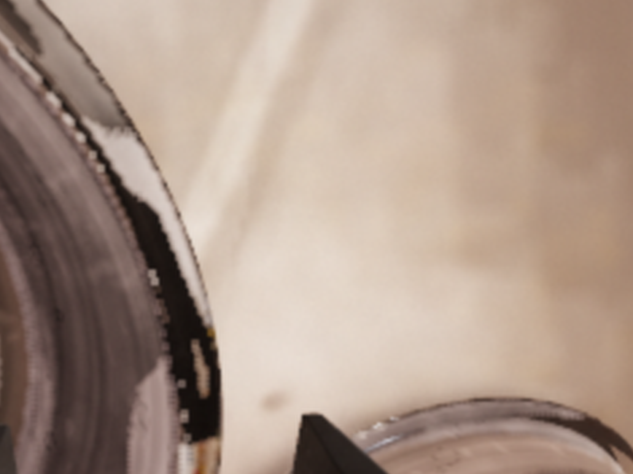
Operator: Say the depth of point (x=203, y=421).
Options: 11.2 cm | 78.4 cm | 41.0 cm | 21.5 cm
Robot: 11.2 cm
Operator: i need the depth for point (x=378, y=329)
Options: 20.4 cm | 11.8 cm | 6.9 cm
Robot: 20.4 cm
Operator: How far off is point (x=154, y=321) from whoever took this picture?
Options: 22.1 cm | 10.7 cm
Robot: 10.7 cm
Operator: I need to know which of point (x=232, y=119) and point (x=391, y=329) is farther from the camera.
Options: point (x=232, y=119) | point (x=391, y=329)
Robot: point (x=391, y=329)
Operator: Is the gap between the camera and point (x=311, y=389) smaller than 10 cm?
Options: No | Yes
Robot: No
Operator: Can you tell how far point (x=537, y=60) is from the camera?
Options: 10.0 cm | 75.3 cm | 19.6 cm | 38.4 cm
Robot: 19.6 cm
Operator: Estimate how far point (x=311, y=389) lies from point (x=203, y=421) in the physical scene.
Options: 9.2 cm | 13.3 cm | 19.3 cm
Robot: 9.2 cm
